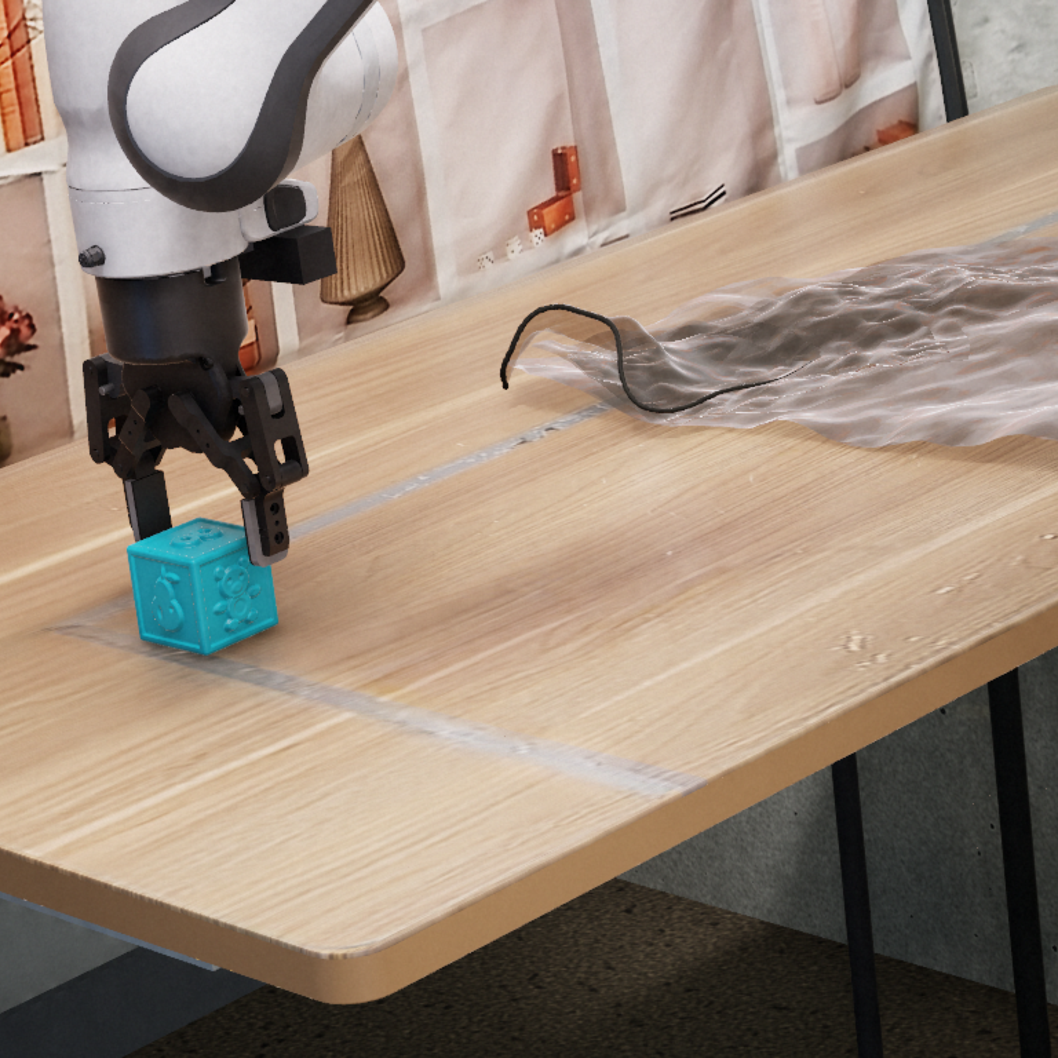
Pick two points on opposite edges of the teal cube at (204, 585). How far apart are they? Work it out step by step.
True size ≈ 7.5 cm
Opposite edges: (133, 596), (272, 575)
Size in pixels = √((272 - 133)² + (596 - 575)²) = 141 px
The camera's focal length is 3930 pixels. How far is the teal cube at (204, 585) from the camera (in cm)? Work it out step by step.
Depth = focal length · true size / size in pixels = 3930 · 7.5 / 141 = 209.0 cm
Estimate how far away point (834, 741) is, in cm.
191.7
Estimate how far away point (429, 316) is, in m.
2.69
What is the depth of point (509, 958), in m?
3.74
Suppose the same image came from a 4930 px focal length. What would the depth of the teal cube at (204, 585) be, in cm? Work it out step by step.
Depth = focal length · true size / size in pixels = 4930 · 7.5 / 141 = 262.2 cm
